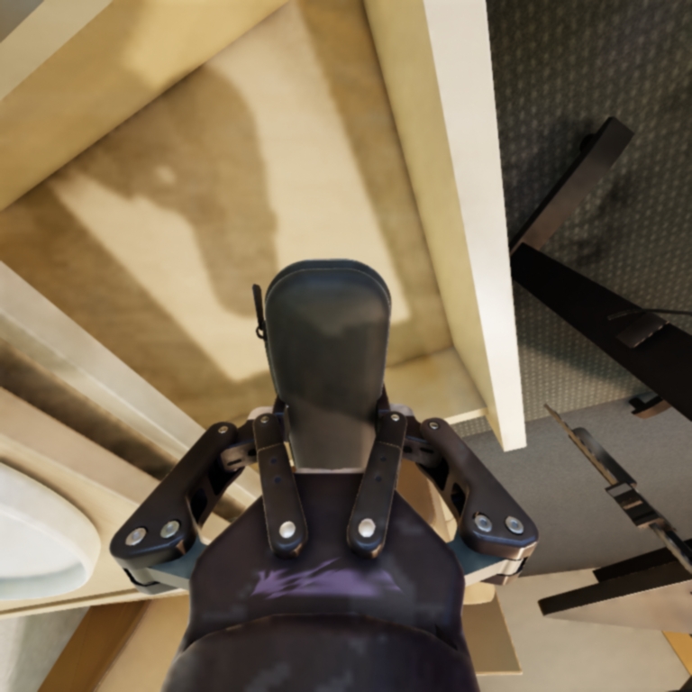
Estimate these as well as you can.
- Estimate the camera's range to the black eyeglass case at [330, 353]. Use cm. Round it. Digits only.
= 13
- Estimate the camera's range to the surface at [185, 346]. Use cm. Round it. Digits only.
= 33
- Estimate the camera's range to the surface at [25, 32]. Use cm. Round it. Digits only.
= 11
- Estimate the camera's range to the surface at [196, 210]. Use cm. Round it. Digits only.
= 24
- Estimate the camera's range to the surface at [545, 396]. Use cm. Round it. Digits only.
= 118
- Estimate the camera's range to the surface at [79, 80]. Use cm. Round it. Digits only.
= 14
